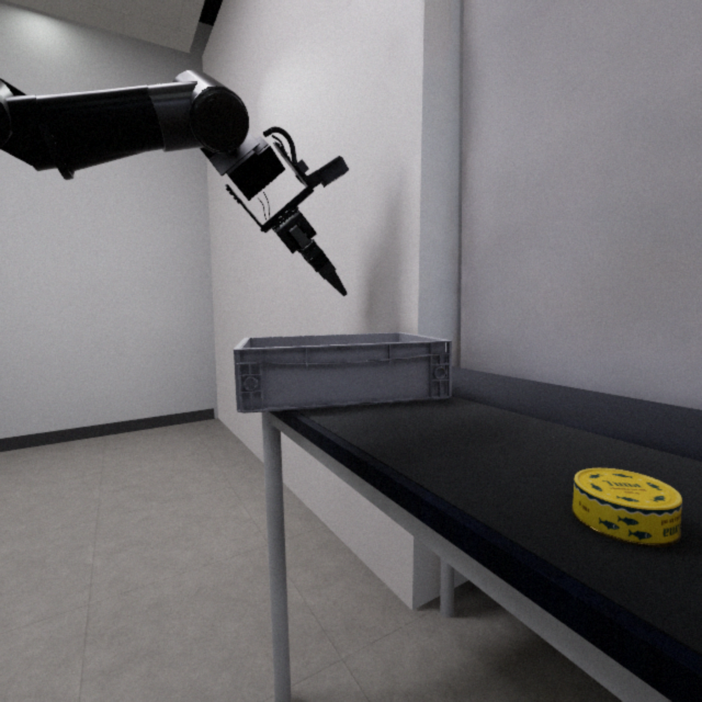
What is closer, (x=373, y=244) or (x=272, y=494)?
(x=272, y=494)

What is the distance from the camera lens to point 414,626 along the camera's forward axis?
1160mm

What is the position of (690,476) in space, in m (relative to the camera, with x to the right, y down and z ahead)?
(0.348, 0.129, 0.404)

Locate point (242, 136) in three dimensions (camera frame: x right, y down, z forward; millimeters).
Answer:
(-147, -293, 538)

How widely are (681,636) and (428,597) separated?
3.996 ft

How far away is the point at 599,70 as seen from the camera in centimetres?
78.5

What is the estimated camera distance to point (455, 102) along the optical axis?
43.59 inches

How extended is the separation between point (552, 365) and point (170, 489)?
1949 millimetres

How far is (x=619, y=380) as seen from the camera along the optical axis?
80.0 centimetres

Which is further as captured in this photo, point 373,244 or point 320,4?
point 320,4

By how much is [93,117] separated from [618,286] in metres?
0.91

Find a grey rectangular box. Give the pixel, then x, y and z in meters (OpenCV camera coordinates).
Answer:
[380,363], at (0.052, 0.023, 0.712)

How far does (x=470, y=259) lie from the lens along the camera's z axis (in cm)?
110.8

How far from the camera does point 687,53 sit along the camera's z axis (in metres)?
0.67

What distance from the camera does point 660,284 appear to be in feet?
2.38

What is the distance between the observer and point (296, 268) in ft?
5.92

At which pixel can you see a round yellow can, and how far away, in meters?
(636,495), 0.307 meters

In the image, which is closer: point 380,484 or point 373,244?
point 380,484

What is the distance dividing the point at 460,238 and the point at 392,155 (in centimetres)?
31.9
